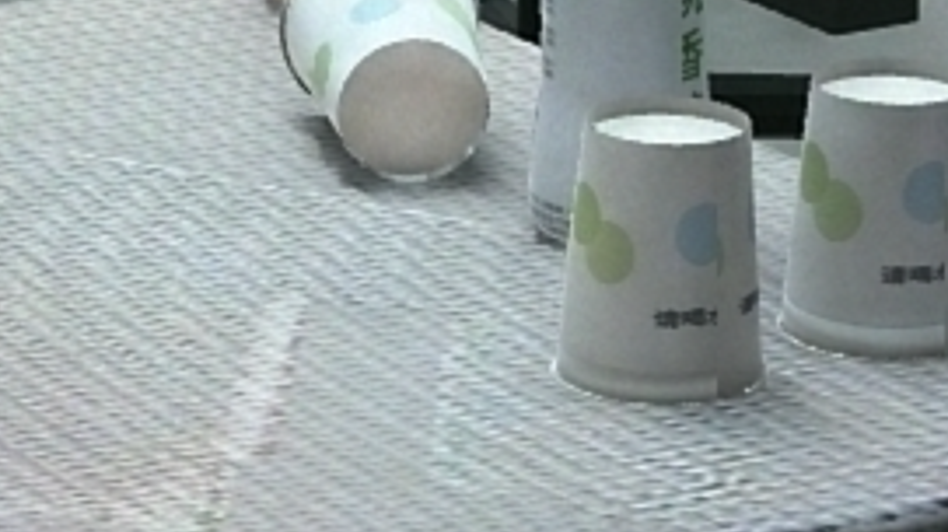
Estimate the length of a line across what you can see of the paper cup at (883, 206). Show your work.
Real size ≈ 10.6 cm
Edges: (883, 56), (883, 364)
Size in the image = 364 - 56 = 308 px
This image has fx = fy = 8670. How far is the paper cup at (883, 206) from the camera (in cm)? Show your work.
Depth = focal length × real size / size in the image = 8670 × 10.6 / 308 = 298.4 cm
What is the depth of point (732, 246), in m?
2.78
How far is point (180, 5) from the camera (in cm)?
322.0
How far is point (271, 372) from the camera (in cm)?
280.8
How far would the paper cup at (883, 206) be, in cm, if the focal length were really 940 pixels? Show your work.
Depth = focal length × real size / size in the image = 940 × 10.6 / 308 = 32.4 cm
